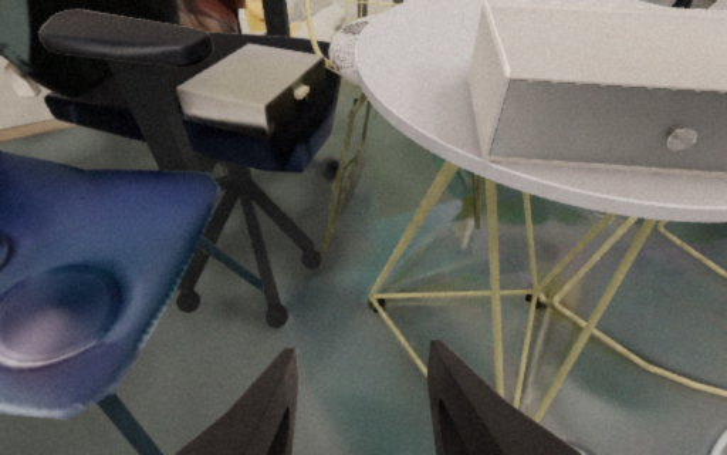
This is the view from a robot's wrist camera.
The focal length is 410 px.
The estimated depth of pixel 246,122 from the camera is 0.731 meters.
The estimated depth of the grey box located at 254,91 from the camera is 0.736 meters.
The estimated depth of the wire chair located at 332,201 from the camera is 0.981 meters.
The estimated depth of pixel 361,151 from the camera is 1.415 meters.
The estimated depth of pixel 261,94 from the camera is 0.729 meters.
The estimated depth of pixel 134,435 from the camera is 0.534 meters.
